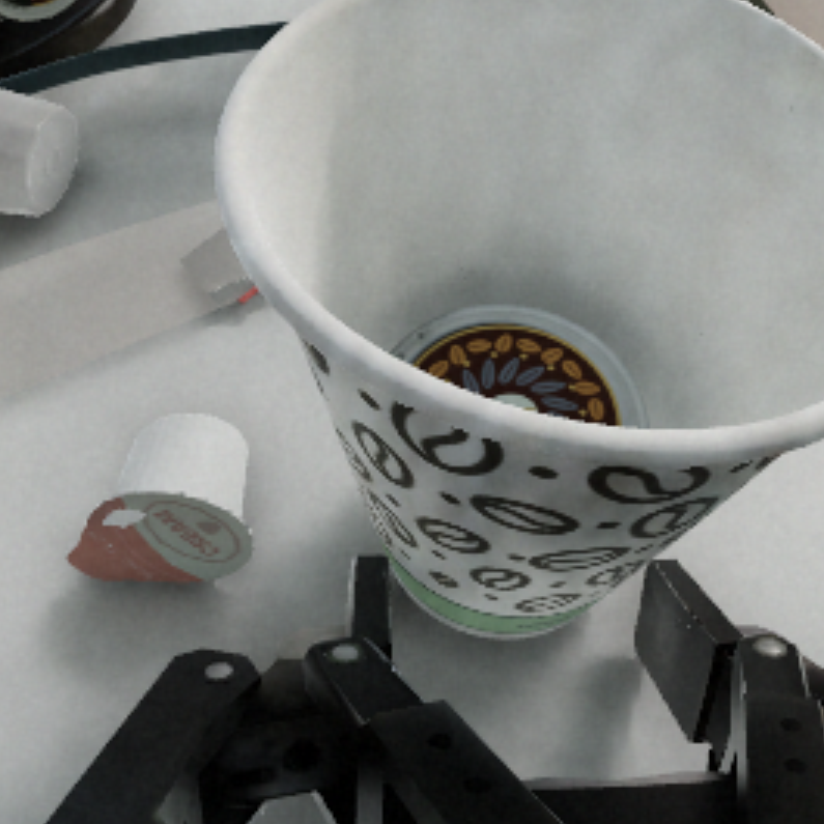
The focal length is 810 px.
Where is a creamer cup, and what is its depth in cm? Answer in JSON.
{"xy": [157, 492], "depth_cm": 15.5}
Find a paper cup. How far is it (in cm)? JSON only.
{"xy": [561, 191], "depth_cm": 14.1}
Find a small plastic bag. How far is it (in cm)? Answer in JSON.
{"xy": [101, 296], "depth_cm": 21.6}
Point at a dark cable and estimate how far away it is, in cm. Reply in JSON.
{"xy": [200, 48], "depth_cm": 22.7}
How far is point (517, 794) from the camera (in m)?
0.083
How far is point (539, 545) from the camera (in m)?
0.103
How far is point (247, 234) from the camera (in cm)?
7.7
